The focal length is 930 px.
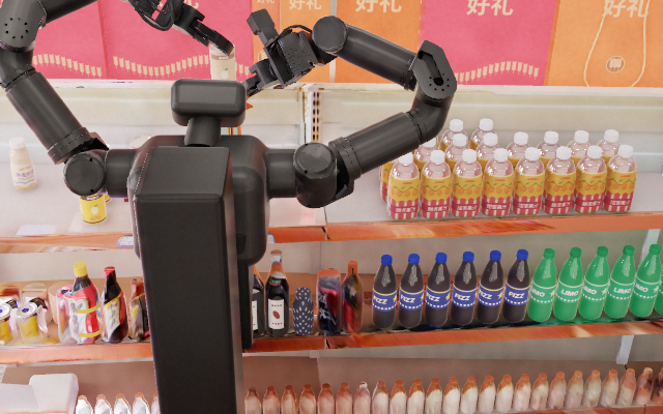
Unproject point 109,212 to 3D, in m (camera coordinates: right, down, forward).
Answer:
(-0.556, 0.014, 2.327)

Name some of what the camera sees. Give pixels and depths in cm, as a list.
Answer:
- soda bottle (435,318): 249.5 cm
- large yellow label bottle (493,203): 230.5 cm
- small tin (29,319): 239.0 cm

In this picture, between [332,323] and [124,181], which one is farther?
[332,323]

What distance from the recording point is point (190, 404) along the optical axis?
5.774ft

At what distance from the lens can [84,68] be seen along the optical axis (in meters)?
2.456

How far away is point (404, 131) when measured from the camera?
6.134ft

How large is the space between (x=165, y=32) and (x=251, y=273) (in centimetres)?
80.9

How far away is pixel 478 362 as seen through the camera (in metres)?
2.881

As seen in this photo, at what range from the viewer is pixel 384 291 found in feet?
7.973

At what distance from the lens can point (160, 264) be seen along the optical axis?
1.582 metres

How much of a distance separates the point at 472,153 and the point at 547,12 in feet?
1.426

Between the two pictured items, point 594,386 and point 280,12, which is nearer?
point 280,12

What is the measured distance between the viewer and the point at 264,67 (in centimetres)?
206.1

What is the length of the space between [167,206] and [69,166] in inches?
14.85

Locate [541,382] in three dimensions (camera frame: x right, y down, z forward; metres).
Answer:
(0.601, 0.503, 2.664)

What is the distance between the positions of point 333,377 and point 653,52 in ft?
4.275

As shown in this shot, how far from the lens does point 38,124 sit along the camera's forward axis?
5.955 feet

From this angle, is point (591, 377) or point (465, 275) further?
point (591, 377)
